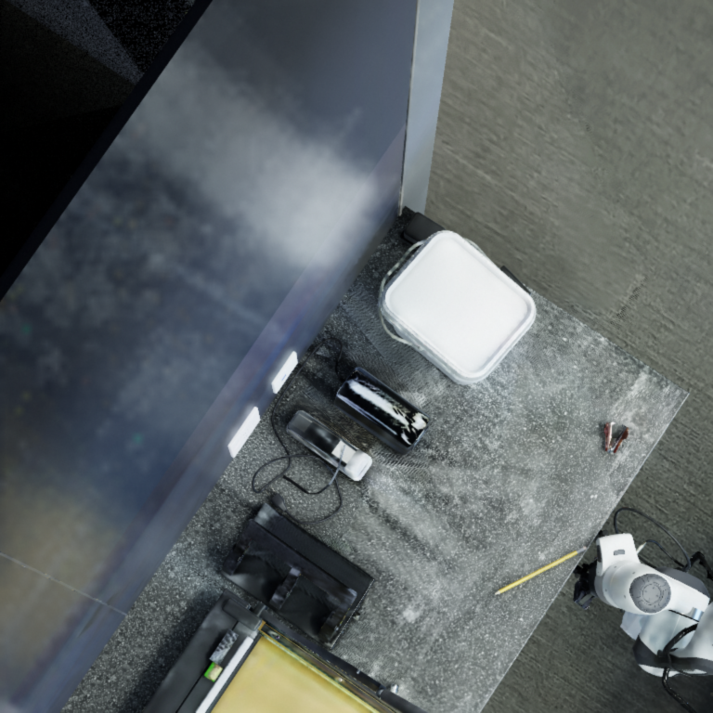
Question: distance the black hole punch at (x=297, y=586) and the point at (x=568, y=412)
[feet]
Answer: 1.9 feet

Question: How far is the point at (x=290, y=645) from the point at (x=669, y=276)? [feet]
Answer: 4.9 feet

Question: Work out how much farther the point at (x=669, y=276) lies from the camera than the black hole punch at (x=297, y=586) does. [feet]
Answer: 3.2 feet

Question: Which is closer to the camera if you compare the point at (x=62, y=499) and the black electric pencil sharpener at (x=361, y=398)?
Answer: The point at (x=62, y=499)

Question: Give me the depth of the point at (x=568, y=412). [feet]
Answer: 14.4 feet

Question: Tell me the distance from the camera to the point at (x=193, y=328). [feet]
Answer: 10.1 feet

